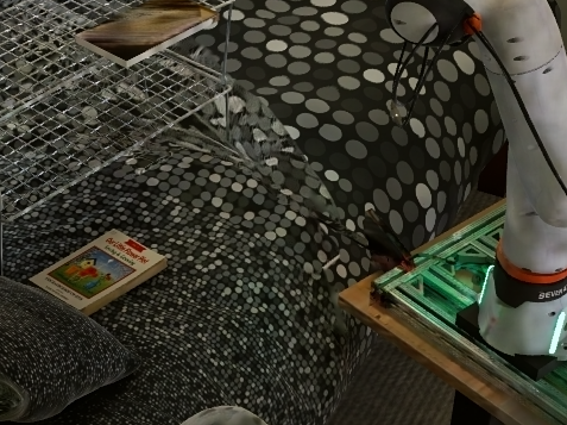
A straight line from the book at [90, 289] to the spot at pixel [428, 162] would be 3 ft long.
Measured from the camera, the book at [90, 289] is 8 ft away.
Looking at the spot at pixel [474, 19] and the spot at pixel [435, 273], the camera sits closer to the spot at pixel [474, 19].
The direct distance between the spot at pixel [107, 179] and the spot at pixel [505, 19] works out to 3 ft.
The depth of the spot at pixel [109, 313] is 7 ft.
